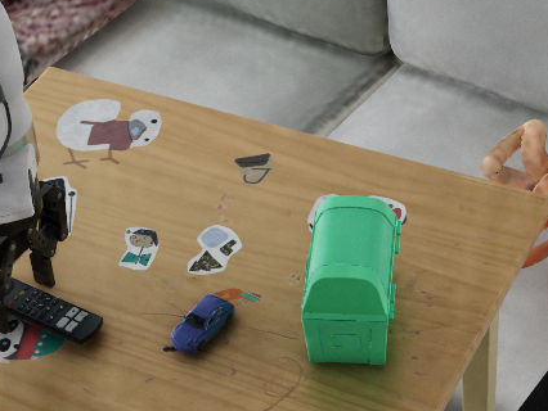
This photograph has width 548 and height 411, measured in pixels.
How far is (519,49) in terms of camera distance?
2.512 meters

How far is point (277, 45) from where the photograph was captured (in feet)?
9.077

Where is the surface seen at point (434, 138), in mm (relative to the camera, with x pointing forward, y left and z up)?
(2550, -252, 106)

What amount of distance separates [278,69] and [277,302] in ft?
3.944

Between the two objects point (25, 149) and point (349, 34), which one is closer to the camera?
point (25, 149)

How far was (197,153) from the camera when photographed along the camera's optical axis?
5.682ft

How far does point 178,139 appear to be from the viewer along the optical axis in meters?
1.752

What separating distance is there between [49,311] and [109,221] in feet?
0.492

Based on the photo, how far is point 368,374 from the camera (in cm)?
147.7

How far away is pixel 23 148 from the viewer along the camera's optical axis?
140.2 centimetres

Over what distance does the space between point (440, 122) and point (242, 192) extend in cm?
95.3

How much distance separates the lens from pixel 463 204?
1643 millimetres

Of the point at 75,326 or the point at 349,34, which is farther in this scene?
the point at 349,34

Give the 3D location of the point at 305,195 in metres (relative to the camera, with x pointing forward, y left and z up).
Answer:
(1.669, -0.032, 0.010)

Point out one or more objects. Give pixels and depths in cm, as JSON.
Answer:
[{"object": "black remote control", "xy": [55, 316], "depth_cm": 153.5}, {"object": "blue toy car", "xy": [202, 323], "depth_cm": 151.2}]

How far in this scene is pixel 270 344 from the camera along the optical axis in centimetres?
151.2

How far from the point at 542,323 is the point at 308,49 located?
0.745 m

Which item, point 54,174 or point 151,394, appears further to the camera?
point 54,174
